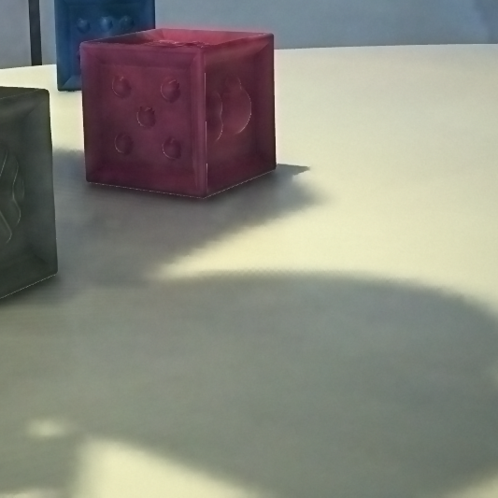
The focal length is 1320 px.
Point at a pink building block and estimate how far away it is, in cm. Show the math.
Pixel: (163, 138)
Edge pixels: (83, 115), (274, 111)
Span in pixels = √((274 - 83)² + (115 - 111)²) = 191 px
Real span ≈ 7.3 cm
Depth = focal length × real span / span in pixels = 1320 × 7.3 / 191 = 50.5 cm
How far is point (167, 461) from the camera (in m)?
0.26
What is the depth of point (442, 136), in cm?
56.1
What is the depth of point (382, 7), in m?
1.33
